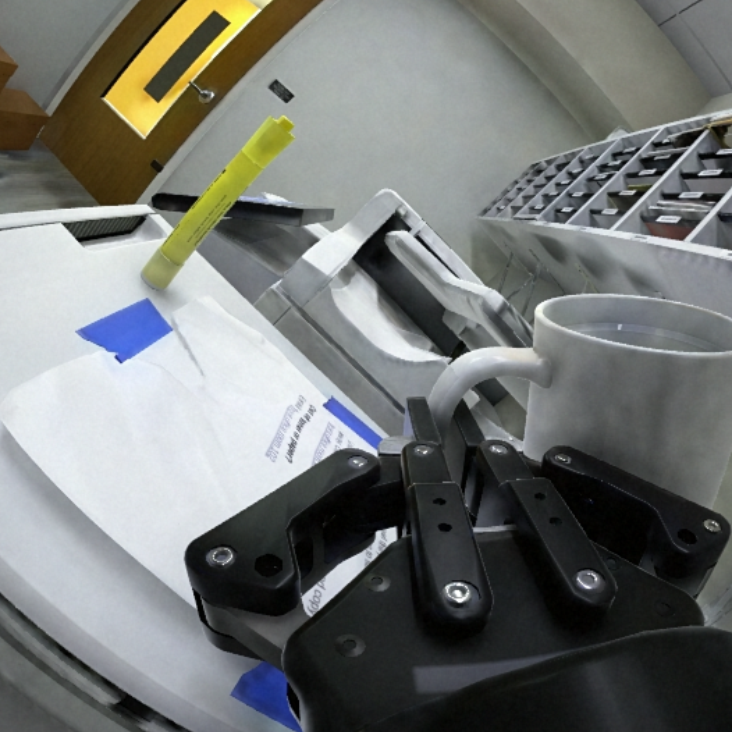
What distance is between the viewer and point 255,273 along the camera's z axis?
492mm

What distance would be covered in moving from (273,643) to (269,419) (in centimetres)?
17.8

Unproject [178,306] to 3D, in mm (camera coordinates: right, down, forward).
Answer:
(-108, -34, 252)

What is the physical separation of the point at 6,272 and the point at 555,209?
1.282m

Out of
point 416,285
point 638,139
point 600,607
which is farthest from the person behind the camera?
point 638,139

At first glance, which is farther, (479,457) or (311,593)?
(311,593)

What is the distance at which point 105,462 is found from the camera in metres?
0.129

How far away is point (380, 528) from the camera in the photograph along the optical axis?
0.405 feet

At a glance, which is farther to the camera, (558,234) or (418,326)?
(558,234)

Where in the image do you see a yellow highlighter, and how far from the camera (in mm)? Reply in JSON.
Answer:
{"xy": [167, 263], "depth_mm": 233}

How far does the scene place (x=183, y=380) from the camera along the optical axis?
0.208 m

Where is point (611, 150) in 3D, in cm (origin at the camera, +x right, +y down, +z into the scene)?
(72.0, -60.9, 111.3)

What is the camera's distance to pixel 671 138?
0.782m

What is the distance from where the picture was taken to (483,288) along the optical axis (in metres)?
0.411

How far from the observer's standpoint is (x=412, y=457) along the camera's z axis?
0.122 m

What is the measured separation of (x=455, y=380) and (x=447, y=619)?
0.301 ft

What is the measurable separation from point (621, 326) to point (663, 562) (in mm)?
130

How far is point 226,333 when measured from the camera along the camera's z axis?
0.269 meters
